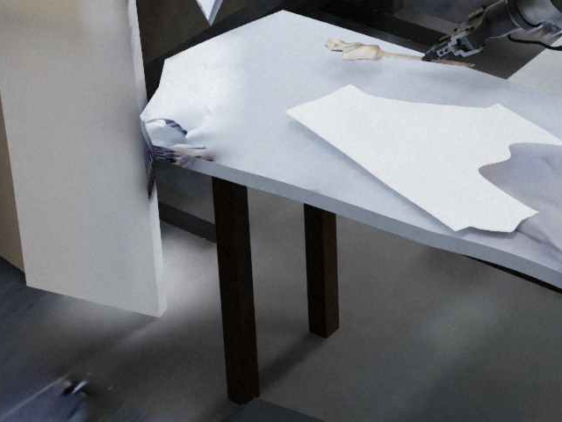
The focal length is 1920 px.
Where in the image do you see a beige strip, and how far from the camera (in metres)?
[349,50], 2.959 metres

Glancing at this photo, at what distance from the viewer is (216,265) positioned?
3.529m

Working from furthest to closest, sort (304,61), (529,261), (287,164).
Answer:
(304,61)
(287,164)
(529,261)

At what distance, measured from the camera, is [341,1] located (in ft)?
14.015

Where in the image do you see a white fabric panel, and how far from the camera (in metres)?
[387,142], 2.746 metres

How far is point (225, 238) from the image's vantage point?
301.0 cm

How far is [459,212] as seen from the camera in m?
2.594

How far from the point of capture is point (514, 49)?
4145mm

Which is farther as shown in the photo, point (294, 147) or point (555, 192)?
point (294, 147)

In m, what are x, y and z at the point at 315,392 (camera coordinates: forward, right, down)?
(3.217, 0.058, 0.304)

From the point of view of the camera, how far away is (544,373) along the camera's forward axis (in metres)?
3.234

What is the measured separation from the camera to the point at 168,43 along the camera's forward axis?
13.747ft

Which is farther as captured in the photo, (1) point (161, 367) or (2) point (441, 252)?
(2) point (441, 252)

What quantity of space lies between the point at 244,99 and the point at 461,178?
42.0cm

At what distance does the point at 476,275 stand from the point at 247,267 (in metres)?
0.585

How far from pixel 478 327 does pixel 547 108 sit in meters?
0.619

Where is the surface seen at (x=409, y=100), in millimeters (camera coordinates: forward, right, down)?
(2872, 193, -165)

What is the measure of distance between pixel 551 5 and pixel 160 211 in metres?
1.128

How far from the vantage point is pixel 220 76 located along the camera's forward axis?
3006 millimetres
